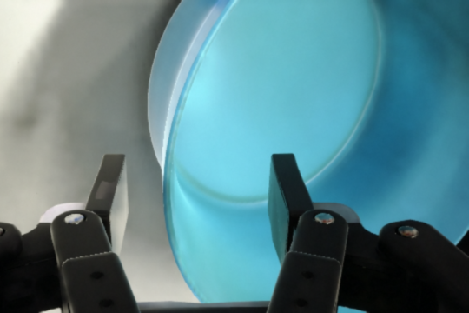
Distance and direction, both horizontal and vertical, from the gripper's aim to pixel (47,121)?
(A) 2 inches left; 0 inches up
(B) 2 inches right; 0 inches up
A
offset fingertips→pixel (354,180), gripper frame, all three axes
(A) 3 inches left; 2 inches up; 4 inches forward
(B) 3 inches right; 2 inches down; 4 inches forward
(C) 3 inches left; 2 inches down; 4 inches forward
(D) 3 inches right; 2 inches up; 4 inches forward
B
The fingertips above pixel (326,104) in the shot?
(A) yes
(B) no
B
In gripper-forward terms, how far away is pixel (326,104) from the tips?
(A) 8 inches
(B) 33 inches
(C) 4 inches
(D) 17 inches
C
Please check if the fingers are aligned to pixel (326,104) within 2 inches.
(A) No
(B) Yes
A
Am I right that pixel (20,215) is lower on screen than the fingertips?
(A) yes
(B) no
A
